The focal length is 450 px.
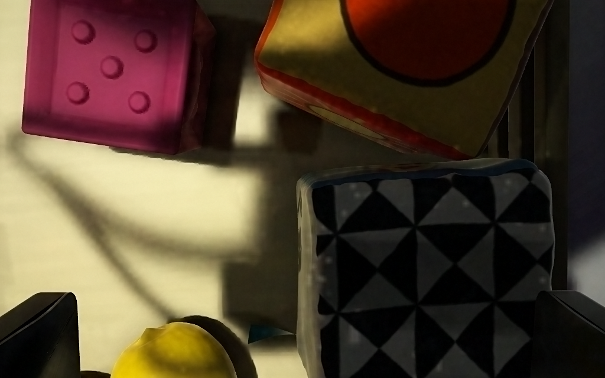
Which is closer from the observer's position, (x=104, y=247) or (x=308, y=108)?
(x=308, y=108)

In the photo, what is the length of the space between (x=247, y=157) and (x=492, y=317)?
12.4 cm

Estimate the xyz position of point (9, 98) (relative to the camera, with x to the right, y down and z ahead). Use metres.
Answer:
(-0.133, -0.041, 0.205)

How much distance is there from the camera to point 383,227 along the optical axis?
0.455 feet

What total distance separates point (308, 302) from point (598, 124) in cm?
17.6

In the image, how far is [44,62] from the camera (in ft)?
0.508

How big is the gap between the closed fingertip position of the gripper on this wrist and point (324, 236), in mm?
42

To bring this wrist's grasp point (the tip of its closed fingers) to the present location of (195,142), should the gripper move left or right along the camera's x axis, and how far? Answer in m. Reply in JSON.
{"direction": "left", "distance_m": 0.048}

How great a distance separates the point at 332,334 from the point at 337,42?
0.089 m

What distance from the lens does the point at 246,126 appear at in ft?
0.693

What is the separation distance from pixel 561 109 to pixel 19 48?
0.745 feet

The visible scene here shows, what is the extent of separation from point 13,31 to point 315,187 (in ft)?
0.530

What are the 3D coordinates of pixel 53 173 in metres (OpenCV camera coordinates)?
(-0.116, -0.007, 0.210)

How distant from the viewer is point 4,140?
0.680 ft

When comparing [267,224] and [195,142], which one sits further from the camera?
[267,224]

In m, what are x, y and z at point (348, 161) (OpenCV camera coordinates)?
(0.022, -0.013, 0.215)

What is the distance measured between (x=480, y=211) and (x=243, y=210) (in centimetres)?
11.3

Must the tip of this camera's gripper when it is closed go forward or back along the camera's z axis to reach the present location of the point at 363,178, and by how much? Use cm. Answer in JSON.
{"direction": "forward", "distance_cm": 4.2}

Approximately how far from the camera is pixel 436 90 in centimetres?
13.4

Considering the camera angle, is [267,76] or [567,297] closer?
[567,297]

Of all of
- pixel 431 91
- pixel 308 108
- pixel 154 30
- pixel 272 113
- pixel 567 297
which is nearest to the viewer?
pixel 567 297

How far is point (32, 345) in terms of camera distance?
0.069 meters

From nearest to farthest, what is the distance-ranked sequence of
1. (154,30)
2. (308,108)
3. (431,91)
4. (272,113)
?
(431,91) → (154,30) → (308,108) → (272,113)

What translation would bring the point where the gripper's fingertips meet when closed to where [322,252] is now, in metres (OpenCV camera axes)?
(0.005, -0.007, 0.040)

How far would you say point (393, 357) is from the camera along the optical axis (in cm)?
14.3

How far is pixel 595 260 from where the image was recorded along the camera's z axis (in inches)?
9.15

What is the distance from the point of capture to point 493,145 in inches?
8.32
